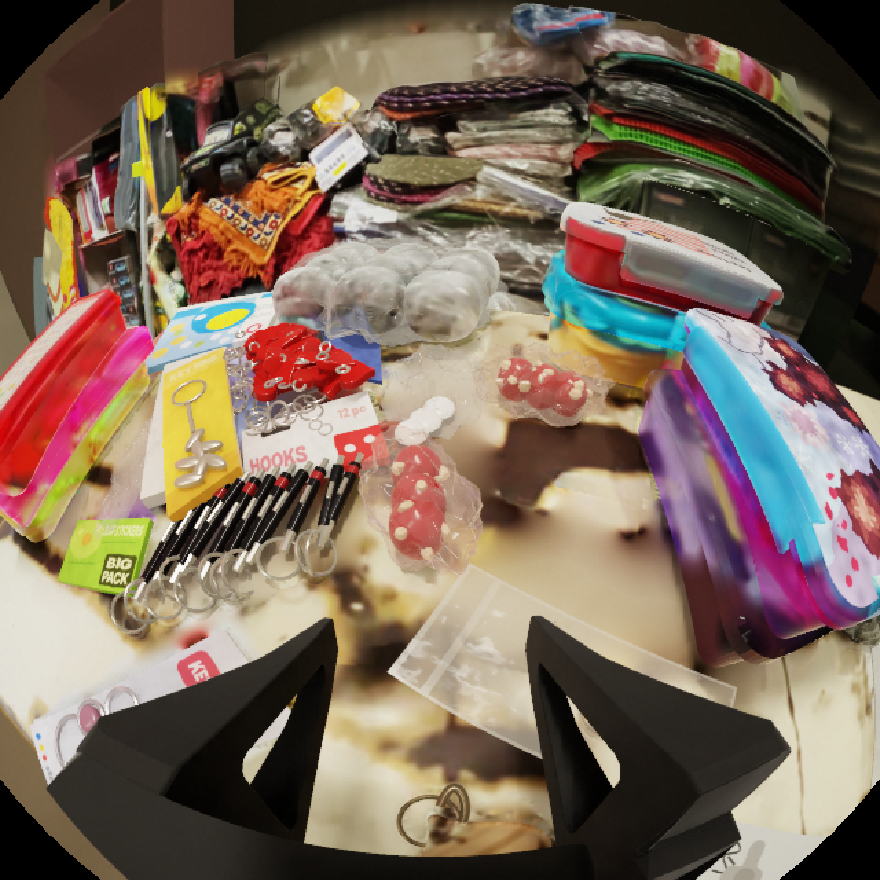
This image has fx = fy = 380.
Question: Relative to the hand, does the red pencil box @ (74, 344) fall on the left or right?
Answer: Left.

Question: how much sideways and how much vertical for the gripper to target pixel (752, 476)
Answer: Right: 5 inches, then up: 1 inch.

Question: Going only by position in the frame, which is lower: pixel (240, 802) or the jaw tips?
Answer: In the frame, pixel (240, 802) appears lower than the jaw tips.

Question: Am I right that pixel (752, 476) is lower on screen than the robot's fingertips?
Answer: No.

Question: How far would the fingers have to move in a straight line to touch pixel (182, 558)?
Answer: Roughly 6 inches.

